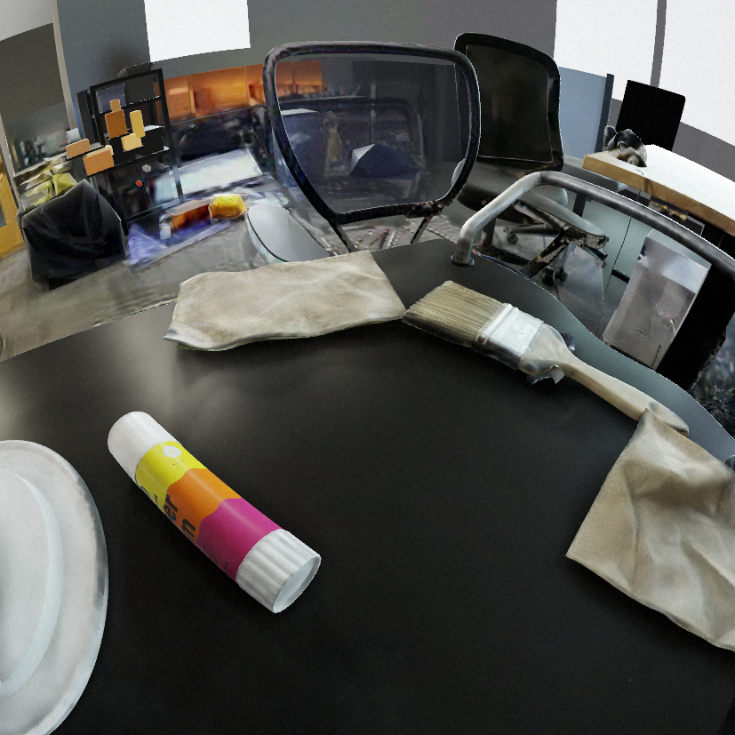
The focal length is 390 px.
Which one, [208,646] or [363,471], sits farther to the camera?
[363,471]

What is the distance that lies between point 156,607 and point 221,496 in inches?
2.47

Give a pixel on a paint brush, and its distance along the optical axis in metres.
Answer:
[443, 317], 0.251 metres

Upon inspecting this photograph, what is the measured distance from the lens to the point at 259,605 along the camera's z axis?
0.13m

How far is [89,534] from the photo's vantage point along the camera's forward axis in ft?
0.46

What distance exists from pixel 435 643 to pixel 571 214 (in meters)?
0.78

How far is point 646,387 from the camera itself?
226mm

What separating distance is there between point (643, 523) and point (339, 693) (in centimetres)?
15.5

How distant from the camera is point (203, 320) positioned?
0.26 metres

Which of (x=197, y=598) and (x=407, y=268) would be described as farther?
(x=407, y=268)

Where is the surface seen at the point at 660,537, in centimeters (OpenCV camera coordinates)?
(14.8, 8.6, 14.2)

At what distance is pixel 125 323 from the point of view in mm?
266

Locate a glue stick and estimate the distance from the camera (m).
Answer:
(166, 477), 0.143 m

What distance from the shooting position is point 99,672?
3.86 inches

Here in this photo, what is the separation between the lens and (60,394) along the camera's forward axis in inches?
8.22

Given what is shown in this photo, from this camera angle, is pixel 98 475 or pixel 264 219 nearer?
pixel 98 475

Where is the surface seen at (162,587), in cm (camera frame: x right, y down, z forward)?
(-8.7, 9.8, 13.3)

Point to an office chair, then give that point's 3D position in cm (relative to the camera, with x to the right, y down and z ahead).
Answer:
(379, 97), at (4.0, -63.8, 75.9)

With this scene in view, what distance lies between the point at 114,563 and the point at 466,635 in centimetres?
15.8

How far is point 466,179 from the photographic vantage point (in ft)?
2.87
